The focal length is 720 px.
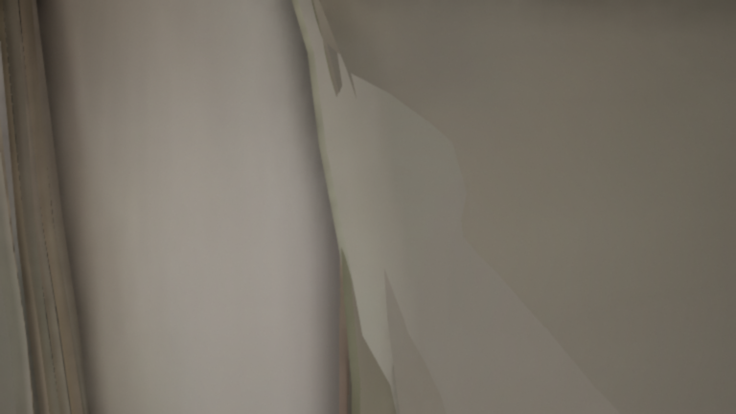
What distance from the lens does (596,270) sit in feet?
0.74

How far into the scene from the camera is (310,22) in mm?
201

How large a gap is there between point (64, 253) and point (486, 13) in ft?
0.54

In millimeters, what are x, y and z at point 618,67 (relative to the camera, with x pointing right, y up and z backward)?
(68, 38, -198)

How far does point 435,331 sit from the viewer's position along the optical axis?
233 millimetres

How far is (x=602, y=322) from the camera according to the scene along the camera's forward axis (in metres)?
0.23

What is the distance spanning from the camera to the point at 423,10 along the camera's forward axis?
0.20m

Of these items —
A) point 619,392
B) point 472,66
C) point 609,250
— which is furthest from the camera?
point 619,392

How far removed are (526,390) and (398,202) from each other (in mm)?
81

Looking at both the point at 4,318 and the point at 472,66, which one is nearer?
the point at 472,66

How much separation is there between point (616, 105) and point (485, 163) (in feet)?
0.13

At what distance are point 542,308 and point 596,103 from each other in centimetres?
6.8

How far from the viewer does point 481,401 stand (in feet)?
0.80

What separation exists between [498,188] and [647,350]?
0.08 m

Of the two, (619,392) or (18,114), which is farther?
(619,392)

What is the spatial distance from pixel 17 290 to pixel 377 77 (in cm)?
13.0

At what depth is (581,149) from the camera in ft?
0.68

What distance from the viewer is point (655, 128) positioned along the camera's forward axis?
0.20 meters

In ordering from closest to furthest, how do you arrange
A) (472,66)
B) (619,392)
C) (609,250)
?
(472,66)
(609,250)
(619,392)

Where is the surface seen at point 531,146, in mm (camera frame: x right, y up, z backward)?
(47, 18, -209)

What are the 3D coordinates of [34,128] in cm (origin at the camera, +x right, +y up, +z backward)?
(-10.4, 2.4, -22.7)

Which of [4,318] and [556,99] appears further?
[4,318]

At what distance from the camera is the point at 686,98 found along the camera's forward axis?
0.20 meters
